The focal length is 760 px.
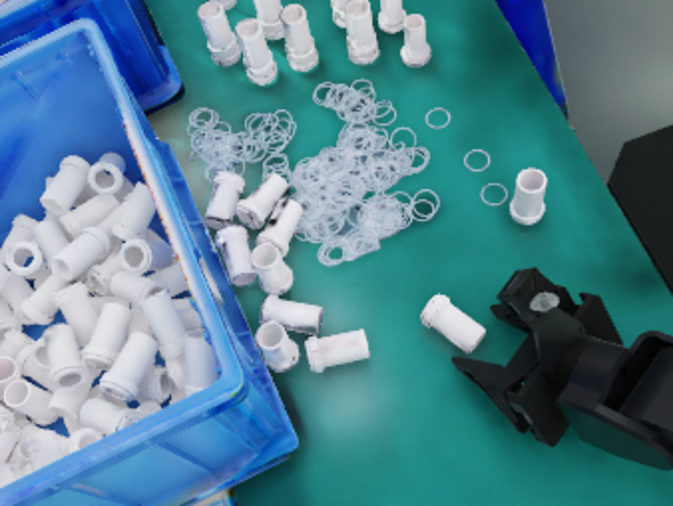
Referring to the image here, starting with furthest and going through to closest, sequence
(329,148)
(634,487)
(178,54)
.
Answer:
(178,54) > (329,148) > (634,487)

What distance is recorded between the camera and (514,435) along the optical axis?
59.4 cm

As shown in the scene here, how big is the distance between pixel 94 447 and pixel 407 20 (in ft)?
1.644

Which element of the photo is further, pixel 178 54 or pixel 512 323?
pixel 178 54

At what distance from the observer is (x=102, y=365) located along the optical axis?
61.5 cm

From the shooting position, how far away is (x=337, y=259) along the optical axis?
0.678 m

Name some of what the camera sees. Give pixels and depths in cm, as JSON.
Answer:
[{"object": "white fitting", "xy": [456, 333], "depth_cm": 61.8}, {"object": "loose fitting", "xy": [60, 345], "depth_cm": 60.8}]

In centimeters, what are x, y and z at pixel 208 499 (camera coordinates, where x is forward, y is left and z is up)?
(60.7, 10.5, -20.2)

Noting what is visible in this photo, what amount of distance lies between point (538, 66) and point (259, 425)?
2.683 feet

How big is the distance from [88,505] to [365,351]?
0.245 metres

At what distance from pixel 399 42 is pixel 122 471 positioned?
510mm

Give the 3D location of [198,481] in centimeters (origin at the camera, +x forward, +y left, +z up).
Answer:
(59.7, 11.1, -18.4)

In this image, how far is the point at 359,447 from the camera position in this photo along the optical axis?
60.7 centimetres

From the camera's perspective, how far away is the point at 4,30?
0.670 m

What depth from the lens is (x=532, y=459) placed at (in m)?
0.583

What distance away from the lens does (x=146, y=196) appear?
0.661 metres

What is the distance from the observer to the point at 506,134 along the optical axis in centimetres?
73.2
